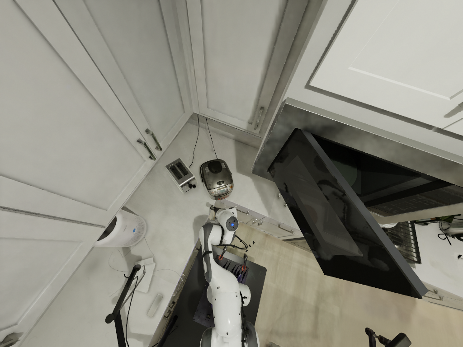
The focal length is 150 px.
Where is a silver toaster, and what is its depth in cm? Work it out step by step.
Pixel: (173, 169)
Edge pixels: (172, 161), (191, 188)
Size in the image = √((191 - 172)² + (188 - 161)²) = 33 px
Actual size ≈ 27.4 cm
Depth = focal length · actual size / size in the image = 150 · 27.4 / 33 = 124.5 cm
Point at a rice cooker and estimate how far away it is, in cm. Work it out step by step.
Pixel: (216, 173)
Edge pixels: (209, 160), (226, 197)
Size in the image = √((226 - 209)² + (197 - 160)²) = 41 px
Actual size ≈ 33.6 cm
Depth = focal length · actual size / size in the image = 150 · 33.6 / 41 = 122.9 cm
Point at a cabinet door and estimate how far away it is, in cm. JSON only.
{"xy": [130, 53], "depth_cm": 49.2}
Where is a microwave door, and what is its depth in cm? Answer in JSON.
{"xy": [334, 236], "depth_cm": 49.8}
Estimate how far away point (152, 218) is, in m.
1.192
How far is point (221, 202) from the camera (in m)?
1.537
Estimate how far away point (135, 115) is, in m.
0.593
